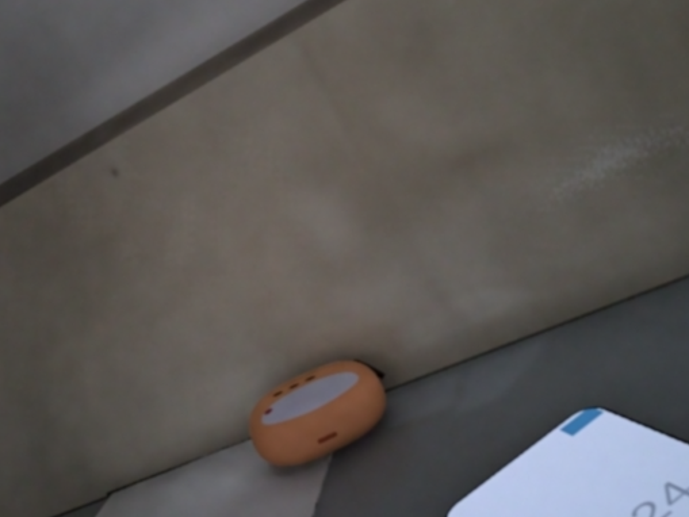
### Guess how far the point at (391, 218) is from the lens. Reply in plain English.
Roughly 40.6 centimeters.

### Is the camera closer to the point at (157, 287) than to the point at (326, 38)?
Nope

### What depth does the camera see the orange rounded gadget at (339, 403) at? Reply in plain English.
That's 39.2 centimeters.

